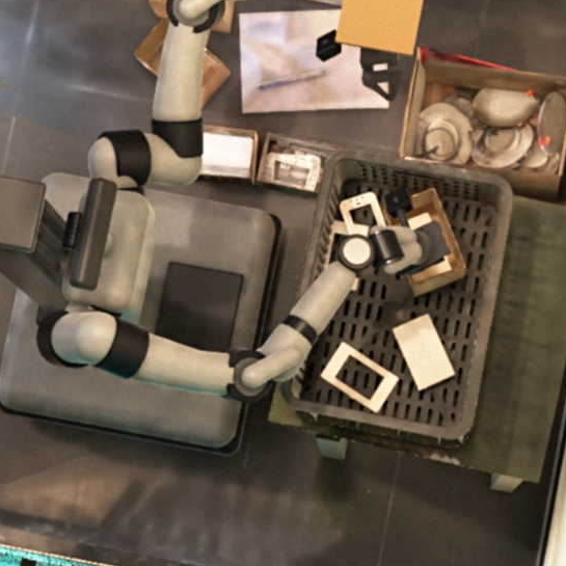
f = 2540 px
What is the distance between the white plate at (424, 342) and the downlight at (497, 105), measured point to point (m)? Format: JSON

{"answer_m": 0.58}

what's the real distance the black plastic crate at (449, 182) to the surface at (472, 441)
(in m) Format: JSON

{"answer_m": 0.48}

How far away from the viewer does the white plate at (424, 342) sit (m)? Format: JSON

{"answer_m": 4.53}

